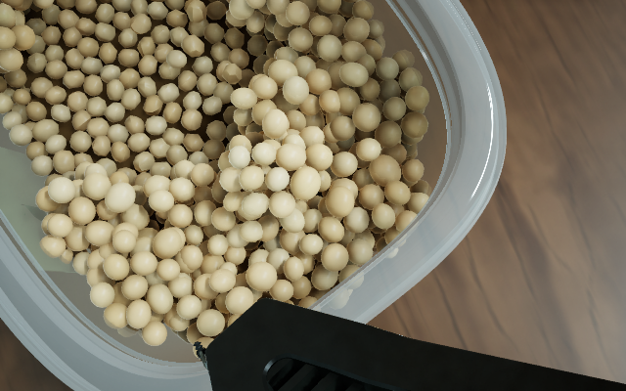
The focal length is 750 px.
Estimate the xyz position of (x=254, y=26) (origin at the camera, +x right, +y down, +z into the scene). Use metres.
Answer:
(-0.015, -0.045, 0.197)

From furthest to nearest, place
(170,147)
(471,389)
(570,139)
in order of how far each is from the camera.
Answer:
(570,139), (170,147), (471,389)

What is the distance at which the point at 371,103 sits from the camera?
0.610ft

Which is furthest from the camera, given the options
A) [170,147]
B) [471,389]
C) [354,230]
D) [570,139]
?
[570,139]

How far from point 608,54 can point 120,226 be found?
158 mm

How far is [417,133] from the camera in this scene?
182 mm

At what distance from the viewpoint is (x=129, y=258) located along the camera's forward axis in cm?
18.8

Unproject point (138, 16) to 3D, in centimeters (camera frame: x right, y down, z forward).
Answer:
(-5.0, -5.2, 21.5)

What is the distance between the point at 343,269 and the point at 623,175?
102 millimetres

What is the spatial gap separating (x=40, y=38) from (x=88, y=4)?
0.056 ft

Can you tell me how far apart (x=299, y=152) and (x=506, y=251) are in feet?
0.283

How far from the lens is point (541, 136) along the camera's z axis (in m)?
0.230

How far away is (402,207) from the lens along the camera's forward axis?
0.182m

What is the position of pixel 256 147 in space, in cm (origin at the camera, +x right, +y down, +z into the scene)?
(-1.3, -1.1, 16.7)

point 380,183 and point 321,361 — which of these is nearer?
point 321,361

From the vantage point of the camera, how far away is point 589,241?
0.223 m

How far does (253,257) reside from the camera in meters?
0.180

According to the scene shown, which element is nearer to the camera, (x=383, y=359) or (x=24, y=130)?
(x=383, y=359)

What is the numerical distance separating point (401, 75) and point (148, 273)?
78 millimetres

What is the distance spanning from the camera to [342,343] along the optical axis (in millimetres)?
131

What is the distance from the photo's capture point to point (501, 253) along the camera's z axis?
22.4 centimetres

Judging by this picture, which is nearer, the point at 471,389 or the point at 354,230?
the point at 471,389
